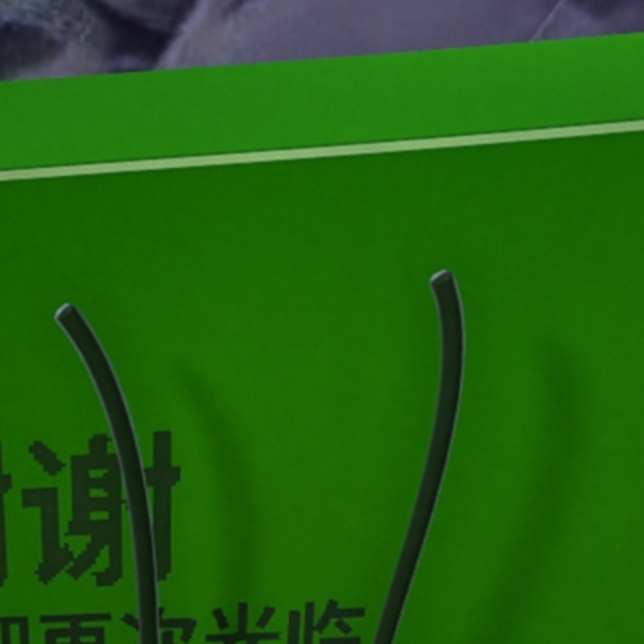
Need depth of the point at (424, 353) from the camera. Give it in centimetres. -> 48.3 centimeters, roughly.
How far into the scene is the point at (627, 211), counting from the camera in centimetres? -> Approximately 47.2 centimeters.
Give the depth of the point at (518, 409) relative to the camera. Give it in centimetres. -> The camera is 49.2 centimeters from the point at (518, 409).
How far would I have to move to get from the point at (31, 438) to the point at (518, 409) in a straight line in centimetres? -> It's about 9.4 centimeters.
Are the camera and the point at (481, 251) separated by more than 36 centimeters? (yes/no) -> Yes.
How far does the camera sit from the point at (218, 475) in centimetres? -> Depth: 49.4 centimeters.
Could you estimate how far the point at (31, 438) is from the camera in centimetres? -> About 48.7 centimeters from the camera.
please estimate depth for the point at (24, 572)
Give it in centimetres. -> Its depth is about 50.6 centimeters.
